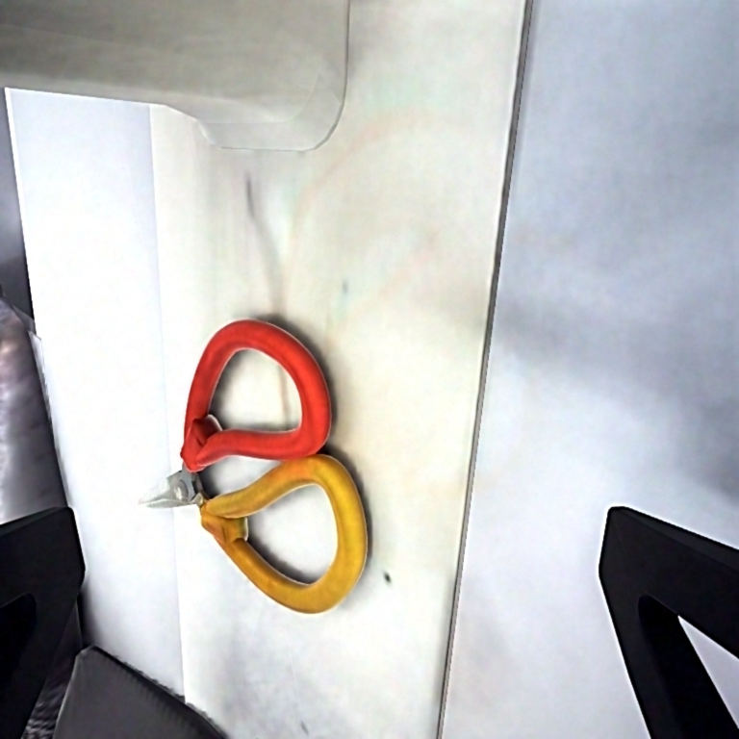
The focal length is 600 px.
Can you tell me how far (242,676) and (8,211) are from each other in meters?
0.57

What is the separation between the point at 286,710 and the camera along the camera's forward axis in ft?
0.86

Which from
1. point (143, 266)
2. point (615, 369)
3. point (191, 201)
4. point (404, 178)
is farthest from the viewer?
point (143, 266)

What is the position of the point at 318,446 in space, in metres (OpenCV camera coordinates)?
(-0.017, 0.025, 0.197)

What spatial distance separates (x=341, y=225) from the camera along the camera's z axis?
0.585 ft

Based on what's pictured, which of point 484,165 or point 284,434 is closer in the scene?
point 484,165

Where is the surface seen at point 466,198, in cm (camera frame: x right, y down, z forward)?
(2.3, -4.1, 14.4)

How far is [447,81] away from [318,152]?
0.05 meters

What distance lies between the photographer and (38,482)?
0.44 metres

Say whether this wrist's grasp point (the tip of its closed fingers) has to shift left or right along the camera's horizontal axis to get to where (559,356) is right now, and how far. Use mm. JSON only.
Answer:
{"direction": "right", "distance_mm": 48}

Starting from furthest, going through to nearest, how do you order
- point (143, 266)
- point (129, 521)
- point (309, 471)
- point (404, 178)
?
point (129, 521), point (143, 266), point (309, 471), point (404, 178)

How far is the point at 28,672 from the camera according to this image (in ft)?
0.29

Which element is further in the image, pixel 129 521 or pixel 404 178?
pixel 129 521

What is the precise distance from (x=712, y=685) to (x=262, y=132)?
17.8cm

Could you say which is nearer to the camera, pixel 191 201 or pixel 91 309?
pixel 191 201

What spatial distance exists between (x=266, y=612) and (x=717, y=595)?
22.1 cm

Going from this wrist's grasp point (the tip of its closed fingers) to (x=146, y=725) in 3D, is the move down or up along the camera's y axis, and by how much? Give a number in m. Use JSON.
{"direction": "down", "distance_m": 0.184}

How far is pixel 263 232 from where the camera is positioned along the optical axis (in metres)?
0.21

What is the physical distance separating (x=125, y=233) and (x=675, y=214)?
25.5cm

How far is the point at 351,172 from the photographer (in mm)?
171

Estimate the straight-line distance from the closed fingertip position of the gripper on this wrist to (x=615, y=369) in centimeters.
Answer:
6.8

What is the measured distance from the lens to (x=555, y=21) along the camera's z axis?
122mm

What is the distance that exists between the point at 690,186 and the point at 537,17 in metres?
0.05

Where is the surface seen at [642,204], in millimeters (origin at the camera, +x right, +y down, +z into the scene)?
(53, -32, 117)

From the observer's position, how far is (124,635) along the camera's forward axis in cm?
42.2

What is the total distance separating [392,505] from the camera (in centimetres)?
18.5

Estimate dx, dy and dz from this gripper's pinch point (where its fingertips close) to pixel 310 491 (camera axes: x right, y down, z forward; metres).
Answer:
(-0.016, 0.015, 0.114)
